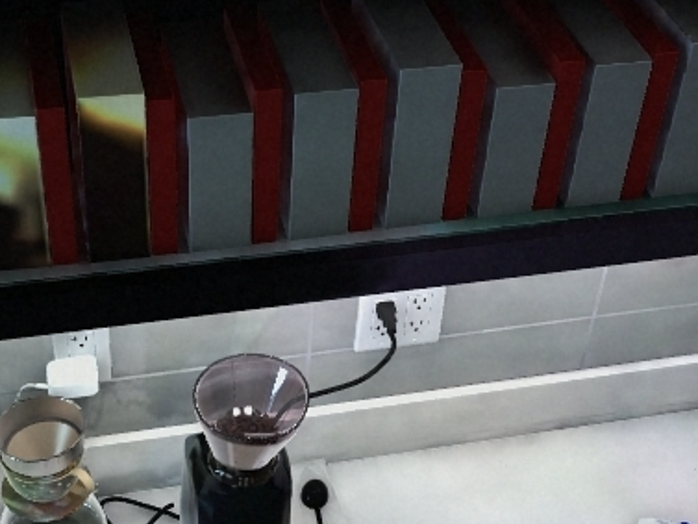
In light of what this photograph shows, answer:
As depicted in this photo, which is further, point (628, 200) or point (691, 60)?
point (628, 200)

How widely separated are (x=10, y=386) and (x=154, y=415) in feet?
0.657

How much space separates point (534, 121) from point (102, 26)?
38.9 centimetres

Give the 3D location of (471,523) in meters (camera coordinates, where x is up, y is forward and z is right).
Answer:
(-0.355, 1.779, 0.166)

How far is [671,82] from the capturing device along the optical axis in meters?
1.199

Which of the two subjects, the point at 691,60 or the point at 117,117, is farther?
the point at 691,60

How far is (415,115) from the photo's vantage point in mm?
1123

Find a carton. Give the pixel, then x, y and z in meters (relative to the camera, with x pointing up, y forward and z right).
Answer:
[108,213], at (0.041, 1.104, -0.206)

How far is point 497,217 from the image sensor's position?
1225 mm

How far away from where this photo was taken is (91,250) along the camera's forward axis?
1.125 metres

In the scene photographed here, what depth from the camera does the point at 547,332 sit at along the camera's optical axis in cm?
180.6

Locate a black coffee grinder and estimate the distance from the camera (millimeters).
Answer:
(236, 523), 1510 millimeters

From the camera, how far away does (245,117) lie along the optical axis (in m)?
1.077

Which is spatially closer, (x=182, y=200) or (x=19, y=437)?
(x=182, y=200)

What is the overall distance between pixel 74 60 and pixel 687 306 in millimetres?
1073

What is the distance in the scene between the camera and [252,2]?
4.418ft

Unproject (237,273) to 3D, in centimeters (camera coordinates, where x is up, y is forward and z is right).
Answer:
(-1.0, 113.6, -9.7)

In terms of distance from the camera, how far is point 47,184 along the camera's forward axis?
107.1 centimetres

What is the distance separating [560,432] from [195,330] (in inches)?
23.65
